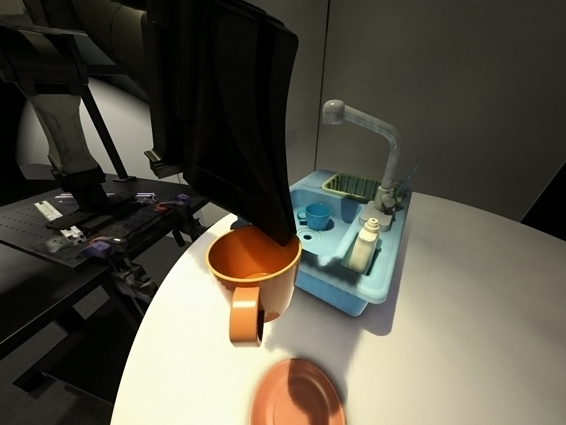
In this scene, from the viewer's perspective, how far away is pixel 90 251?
1.256ft

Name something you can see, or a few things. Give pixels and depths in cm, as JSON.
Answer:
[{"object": "yellow green dish rack", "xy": [376, 180], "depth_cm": 51.7}, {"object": "blue cup", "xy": [315, 218], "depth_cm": 40.8}, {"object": "cream bottle", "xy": [361, 244], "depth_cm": 26.5}, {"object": "orange cup", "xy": [240, 280], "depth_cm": 9.4}]

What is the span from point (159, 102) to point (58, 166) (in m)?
0.528

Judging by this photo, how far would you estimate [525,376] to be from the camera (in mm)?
237

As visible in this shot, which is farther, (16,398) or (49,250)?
(16,398)

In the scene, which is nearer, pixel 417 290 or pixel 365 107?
pixel 417 290

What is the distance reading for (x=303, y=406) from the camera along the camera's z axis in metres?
0.212

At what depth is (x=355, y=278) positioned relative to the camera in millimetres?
246

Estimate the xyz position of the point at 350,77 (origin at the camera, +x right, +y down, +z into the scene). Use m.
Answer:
(0.307, -0.613, 0.870)

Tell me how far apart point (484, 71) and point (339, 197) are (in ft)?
2.658

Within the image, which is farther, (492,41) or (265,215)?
(492,41)

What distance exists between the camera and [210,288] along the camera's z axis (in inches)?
13.84

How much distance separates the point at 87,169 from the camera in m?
0.451

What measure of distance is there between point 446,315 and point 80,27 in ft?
1.748

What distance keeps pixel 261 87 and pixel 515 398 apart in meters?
0.413

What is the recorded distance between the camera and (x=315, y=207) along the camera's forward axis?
17.97 inches

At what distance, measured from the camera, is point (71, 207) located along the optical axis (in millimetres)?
591

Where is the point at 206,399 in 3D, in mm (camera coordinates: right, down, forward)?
(-89, 216, 222)
